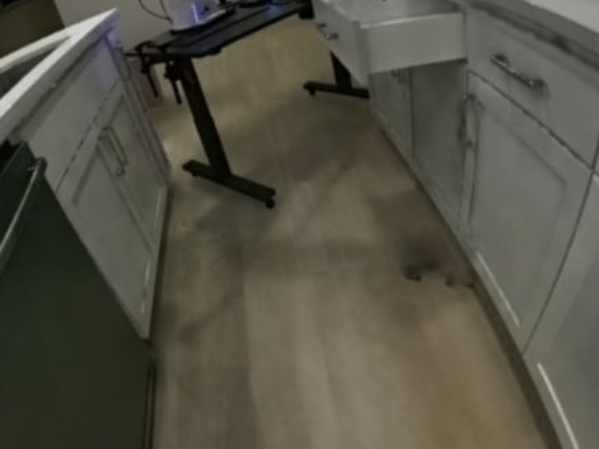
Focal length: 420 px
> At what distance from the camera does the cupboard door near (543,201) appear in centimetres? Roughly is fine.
81 cm.
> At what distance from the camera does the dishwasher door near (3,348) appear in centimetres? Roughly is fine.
55 cm.
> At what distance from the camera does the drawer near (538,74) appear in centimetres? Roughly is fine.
69 cm.
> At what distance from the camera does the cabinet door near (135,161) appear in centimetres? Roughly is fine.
155 cm.
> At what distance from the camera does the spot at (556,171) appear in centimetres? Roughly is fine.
73 cm.
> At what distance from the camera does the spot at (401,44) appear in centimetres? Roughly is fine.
95 cm.
